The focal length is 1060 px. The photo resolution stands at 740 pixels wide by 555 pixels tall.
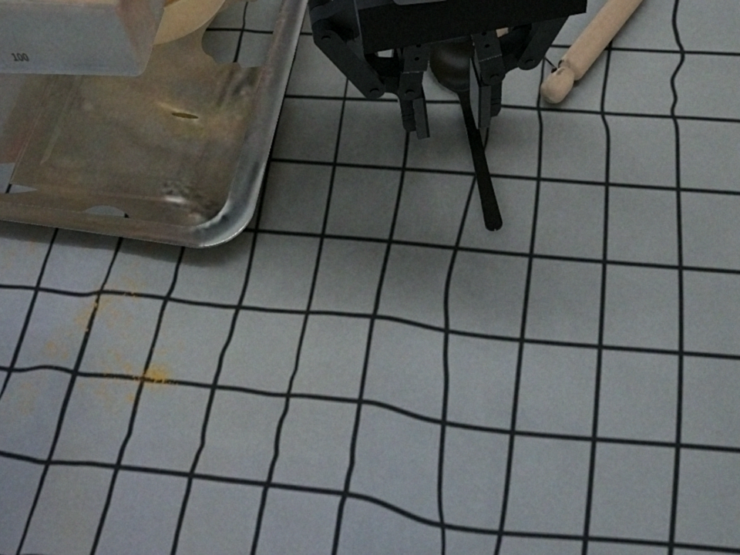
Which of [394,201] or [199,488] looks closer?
[199,488]

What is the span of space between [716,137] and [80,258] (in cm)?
35.5

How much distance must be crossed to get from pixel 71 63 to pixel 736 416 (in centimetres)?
38.7

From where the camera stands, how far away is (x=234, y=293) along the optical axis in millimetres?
562

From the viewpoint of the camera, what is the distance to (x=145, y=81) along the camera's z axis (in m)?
0.641

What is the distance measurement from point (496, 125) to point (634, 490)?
22.1 cm

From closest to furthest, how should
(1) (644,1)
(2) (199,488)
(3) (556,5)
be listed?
(3) (556,5) → (2) (199,488) → (1) (644,1)

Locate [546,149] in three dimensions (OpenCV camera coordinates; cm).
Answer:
(9.8, -7.1, 58.9)

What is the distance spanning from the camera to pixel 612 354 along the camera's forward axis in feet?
1.721

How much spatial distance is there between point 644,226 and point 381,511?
20.4 cm

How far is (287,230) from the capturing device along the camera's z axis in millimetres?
579

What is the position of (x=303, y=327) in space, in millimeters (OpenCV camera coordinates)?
(-35, 26, 547)

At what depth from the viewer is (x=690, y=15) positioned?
24.69 inches

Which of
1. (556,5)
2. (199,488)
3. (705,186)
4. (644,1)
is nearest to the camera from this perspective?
(556,5)

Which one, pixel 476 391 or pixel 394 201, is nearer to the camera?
pixel 476 391

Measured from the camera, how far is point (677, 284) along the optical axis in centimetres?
54.0

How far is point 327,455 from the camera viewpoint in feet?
1.679

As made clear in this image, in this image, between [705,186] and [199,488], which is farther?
[705,186]

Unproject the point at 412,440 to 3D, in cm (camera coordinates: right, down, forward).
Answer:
(2.0, 7.9, 51.2)

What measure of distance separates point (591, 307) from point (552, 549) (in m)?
0.126

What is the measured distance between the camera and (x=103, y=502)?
511 millimetres

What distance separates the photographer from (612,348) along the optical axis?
1.726ft

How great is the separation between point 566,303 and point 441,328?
0.065 m
